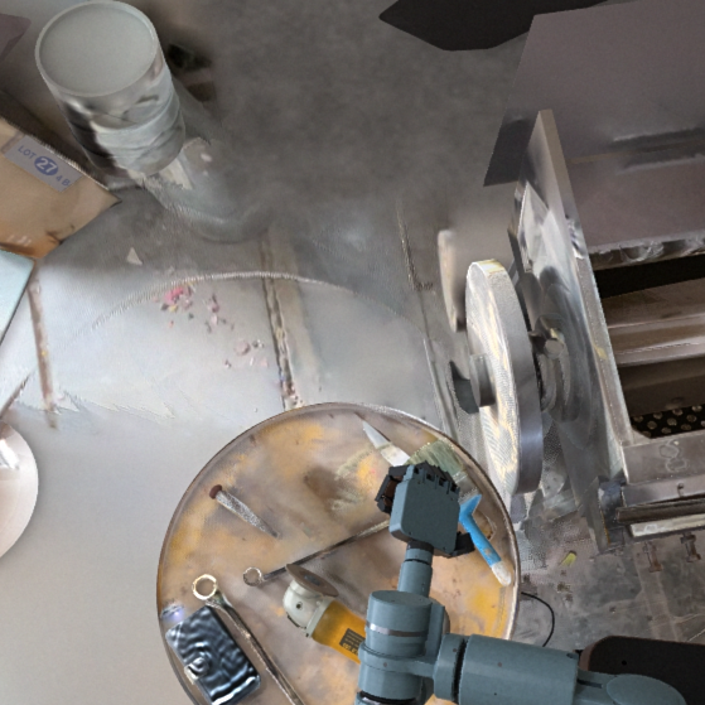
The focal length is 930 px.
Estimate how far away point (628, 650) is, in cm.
215.1
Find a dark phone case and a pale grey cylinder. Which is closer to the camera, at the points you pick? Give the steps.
Dark phone case: at (238, 677), depth ≈ 149.7 cm
Pale grey cylinder: at (111, 81), depth ≈ 257.9 cm
Comparison: 149.7 < 257.9
Answer: dark phone case
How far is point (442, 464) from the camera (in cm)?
162.9
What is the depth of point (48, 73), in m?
2.58
